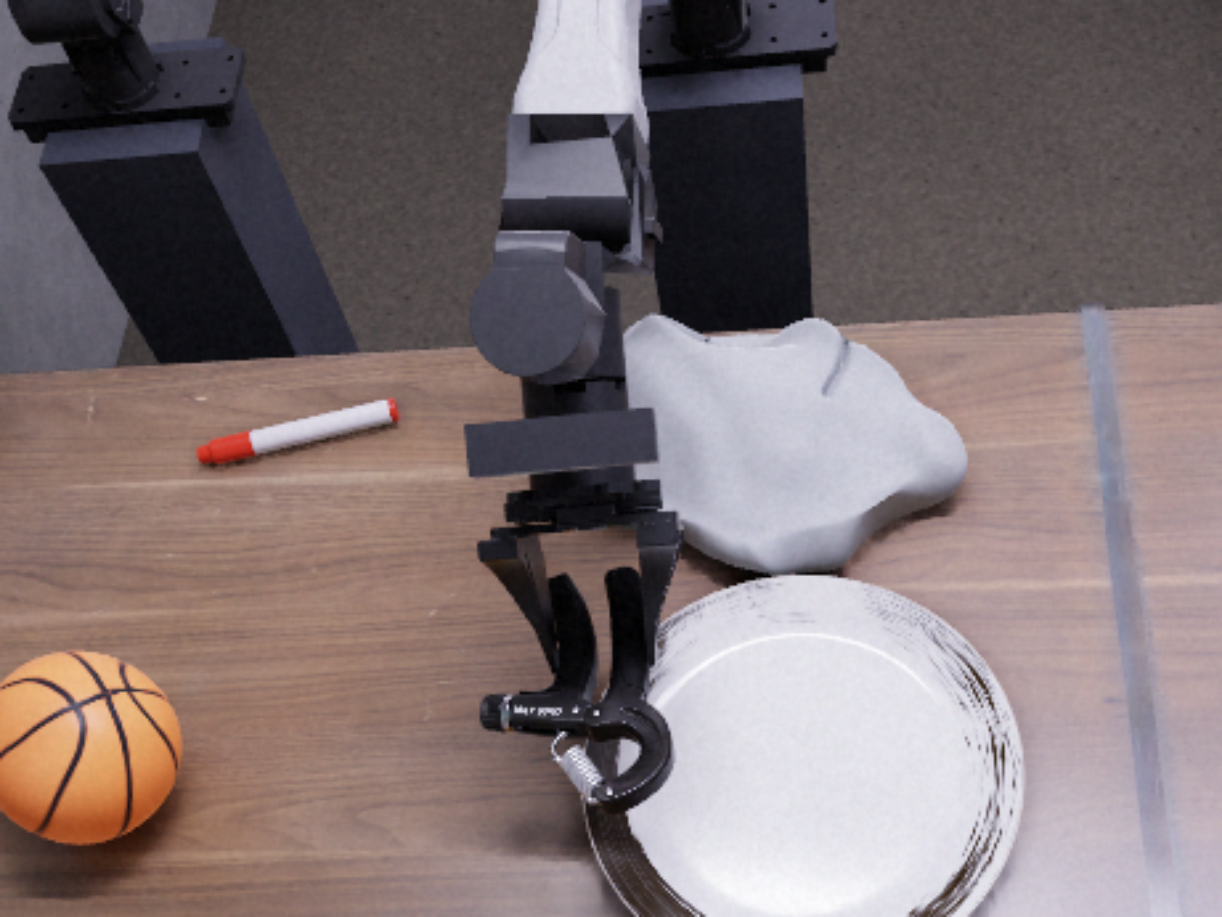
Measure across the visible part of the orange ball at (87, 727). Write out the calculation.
True size: about 11.2 cm
Edge pixels: (35, 834), (121, 661)
Size in pixels = sqrt((121 - 35)^2 + (834 - 661)^2) = 193 px
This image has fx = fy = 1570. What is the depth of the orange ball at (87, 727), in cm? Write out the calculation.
Depth = focal length * true size / size in pixels = 1570 * 11.2 / 193 = 91.1 cm
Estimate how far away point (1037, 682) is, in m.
0.950
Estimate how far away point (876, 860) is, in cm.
90.4
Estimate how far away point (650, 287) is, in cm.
230.7
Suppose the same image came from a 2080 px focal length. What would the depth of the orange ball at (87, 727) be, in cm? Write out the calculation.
Depth = focal length * true size / size in pixels = 2080 * 11.2 / 193 = 120.7 cm
